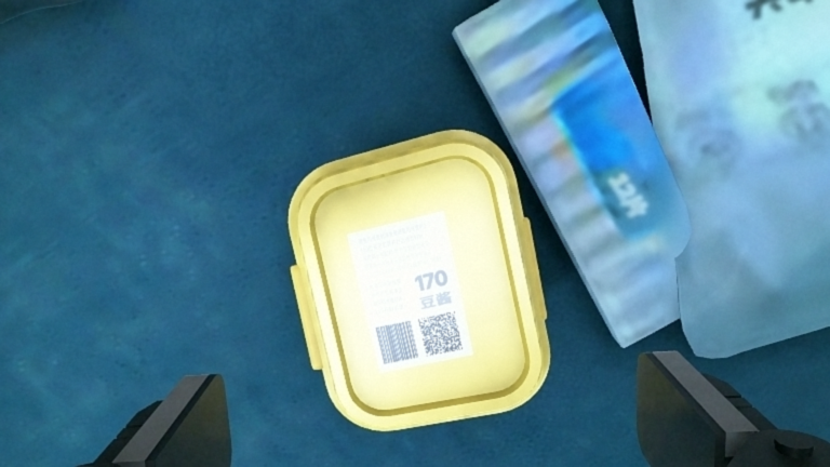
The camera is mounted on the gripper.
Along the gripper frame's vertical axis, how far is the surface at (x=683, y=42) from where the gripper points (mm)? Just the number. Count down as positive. -83
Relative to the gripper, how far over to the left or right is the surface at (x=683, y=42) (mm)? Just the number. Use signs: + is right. 96
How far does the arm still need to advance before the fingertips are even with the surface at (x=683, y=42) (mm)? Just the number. 125
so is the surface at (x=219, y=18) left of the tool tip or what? yes
